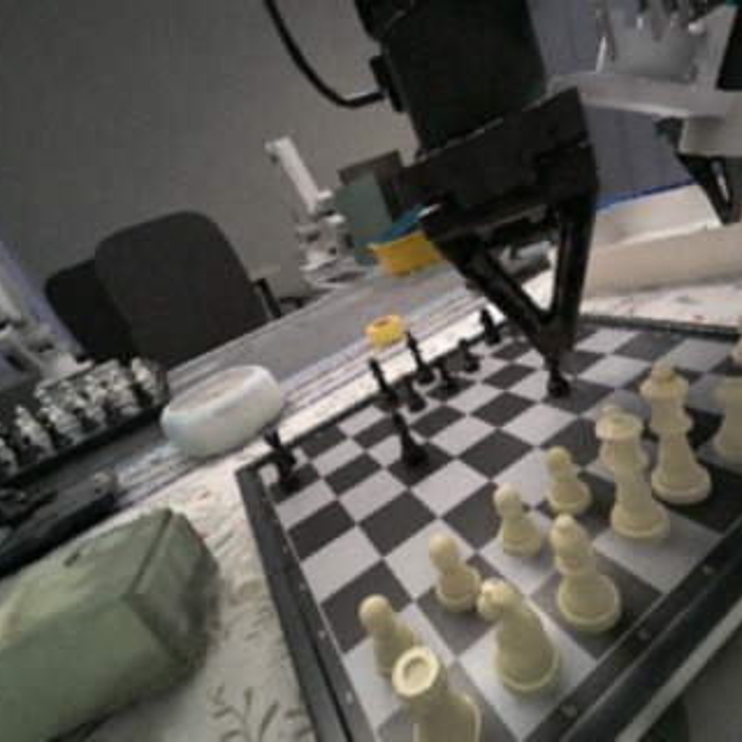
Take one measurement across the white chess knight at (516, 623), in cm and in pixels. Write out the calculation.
Actual size: about 3.1 cm
Opposite edges: (504, 582), (538, 697)
Size in pixels = sqrt((538 - 504)^2 + (697 - 582)^2) = 120 px
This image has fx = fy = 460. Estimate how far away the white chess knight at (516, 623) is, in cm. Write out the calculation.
Distance = focal length * actual size / size in pixels = 460 * 3.1 / 120 = 11.9 cm
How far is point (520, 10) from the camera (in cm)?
16.3
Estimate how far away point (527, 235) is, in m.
0.189
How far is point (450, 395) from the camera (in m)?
0.289
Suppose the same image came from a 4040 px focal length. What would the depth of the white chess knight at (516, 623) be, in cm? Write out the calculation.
Distance = focal length * actual size / size in pixels = 4040 * 3.1 / 120 = 104.4 cm
